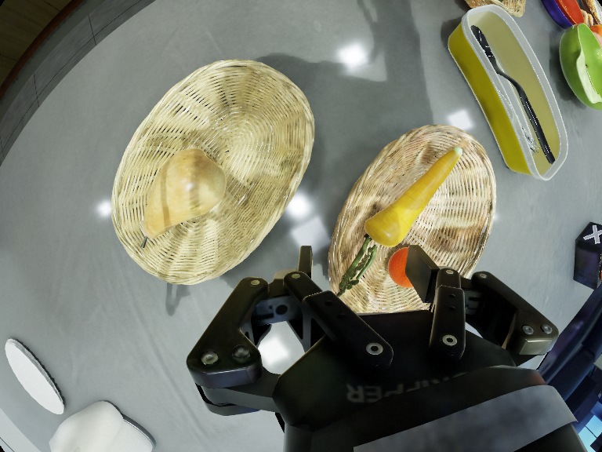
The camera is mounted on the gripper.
Operator: Distance of the yellow-orange carrot at x=415, y=199 from the lens, in meters?
Robot: Looking through the camera, the yellow-orange carrot at x=415, y=199 is about 0.239 m away.
Operator: Determine whether the spot at pixel x=121, y=302 is positioned at a distance of less than 0.2 m from the camera.
Robot: nope
Operator: From the camera, how far is the wicker basket at x=286, y=178, in meters?
Robot: Measured from the camera, the wicker basket at x=286, y=178 is 0.231 m away.
